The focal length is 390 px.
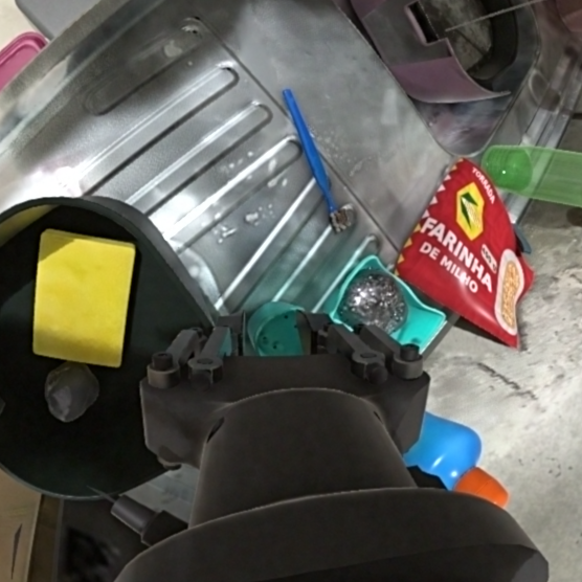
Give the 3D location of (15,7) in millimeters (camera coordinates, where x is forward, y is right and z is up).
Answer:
(719, -827, 807)

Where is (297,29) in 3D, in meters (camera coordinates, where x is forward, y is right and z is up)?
(0.326, 0.014, 0.258)

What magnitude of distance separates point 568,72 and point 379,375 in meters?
0.73

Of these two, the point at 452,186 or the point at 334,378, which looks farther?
the point at 452,186

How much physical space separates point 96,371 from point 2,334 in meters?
0.10

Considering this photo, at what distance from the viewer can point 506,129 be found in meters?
0.48

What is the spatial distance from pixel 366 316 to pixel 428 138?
22.5 cm

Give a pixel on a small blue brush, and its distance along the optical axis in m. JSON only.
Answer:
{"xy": [303, 133], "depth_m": 0.354}

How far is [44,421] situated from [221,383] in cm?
31.2

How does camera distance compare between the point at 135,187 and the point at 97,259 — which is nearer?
the point at 97,259

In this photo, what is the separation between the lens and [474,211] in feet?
1.38

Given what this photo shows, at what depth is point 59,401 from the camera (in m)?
0.29

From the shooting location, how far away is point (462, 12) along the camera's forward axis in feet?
1.53

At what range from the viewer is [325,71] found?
1.152ft

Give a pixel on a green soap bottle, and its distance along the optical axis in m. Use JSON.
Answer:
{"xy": [532, 171], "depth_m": 0.391}

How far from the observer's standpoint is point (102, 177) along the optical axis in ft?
0.99

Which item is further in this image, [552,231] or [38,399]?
[552,231]

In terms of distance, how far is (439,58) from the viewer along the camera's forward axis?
39.7cm

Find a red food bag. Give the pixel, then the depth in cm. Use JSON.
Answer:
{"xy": [454, 239], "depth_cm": 41.1}

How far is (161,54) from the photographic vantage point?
285 mm
